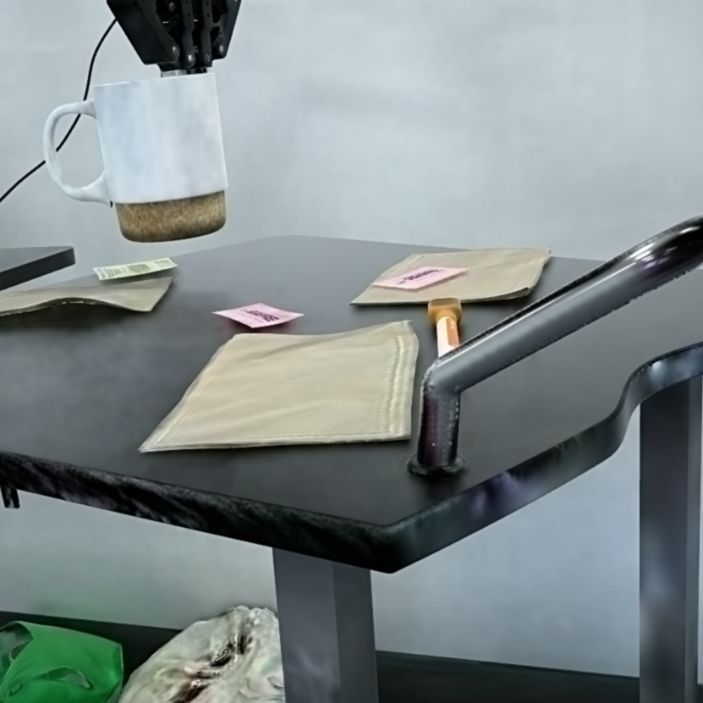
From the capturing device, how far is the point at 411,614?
1.75 m

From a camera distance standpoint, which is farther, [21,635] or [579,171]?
[21,635]

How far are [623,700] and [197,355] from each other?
54.89 inches

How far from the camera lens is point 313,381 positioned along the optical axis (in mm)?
457

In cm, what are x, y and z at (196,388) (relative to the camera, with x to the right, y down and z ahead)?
(-7.2, 1.7, 46.1)

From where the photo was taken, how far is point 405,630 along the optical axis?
5.789ft

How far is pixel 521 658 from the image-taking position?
1.71m

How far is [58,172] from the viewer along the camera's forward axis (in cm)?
70.7

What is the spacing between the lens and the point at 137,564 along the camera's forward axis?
1.90 metres

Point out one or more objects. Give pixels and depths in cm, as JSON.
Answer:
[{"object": "beige rectangle", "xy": [230, 402], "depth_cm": 43.7}, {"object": "pink sweetener sachet", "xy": [412, 277], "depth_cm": 64.7}, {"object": "pink packet", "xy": [254, 318], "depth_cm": 58.3}, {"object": "white mug", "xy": [177, 157], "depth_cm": 68.2}]

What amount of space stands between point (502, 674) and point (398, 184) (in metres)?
0.86

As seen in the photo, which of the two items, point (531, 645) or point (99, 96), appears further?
point (531, 645)

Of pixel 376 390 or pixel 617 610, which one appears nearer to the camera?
pixel 376 390

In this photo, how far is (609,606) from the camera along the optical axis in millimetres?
1638

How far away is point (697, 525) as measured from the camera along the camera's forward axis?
633 mm

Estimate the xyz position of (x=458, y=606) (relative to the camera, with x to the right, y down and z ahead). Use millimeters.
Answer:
(183, 438, 1719)

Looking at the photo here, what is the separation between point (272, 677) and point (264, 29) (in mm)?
1068

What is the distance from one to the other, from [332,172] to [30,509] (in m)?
0.93
